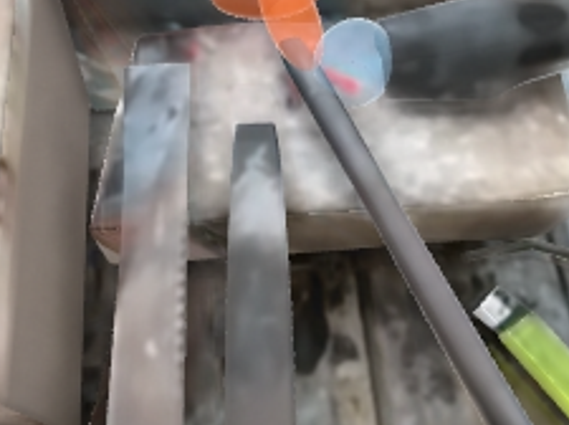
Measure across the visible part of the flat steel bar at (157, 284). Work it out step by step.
Physical span ≈ 2.3 cm
Endpoints: (116, 283), (186, 286)
Span in the image = √((186 - 116)² + (286 - 283)²) = 70 px
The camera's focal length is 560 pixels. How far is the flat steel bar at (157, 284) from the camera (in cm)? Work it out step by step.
Depth = focal length × physical span / span in the image = 560 × 2.3 / 70 = 18.4 cm
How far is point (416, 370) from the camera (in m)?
0.238
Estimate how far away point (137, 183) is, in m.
0.200
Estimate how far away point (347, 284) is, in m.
0.253
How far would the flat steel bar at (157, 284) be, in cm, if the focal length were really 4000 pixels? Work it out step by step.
Depth = focal length × physical span / span in the image = 4000 × 2.3 / 70 = 131.4 cm
